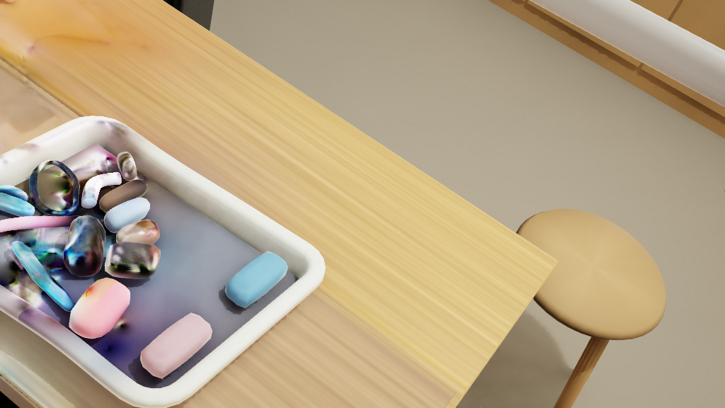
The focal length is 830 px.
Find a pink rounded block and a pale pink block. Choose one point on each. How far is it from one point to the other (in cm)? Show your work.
Pink rounded block: pixel (99, 319), depth ≈ 76.6 cm
Pale pink block: pixel (168, 353), depth ≈ 76.3 cm
Gap across the image ≈ 7.1 cm
Depth gap = 76.6 - 76.3 = 0.3 cm
Distance = √(gap across the image² + depth gap²) = √(7.1² + 0.3²) = 7.1 cm
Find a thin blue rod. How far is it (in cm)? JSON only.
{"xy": [50, 289], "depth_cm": 79.3}
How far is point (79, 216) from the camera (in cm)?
84.0
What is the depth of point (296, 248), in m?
0.899
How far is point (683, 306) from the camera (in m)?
2.237
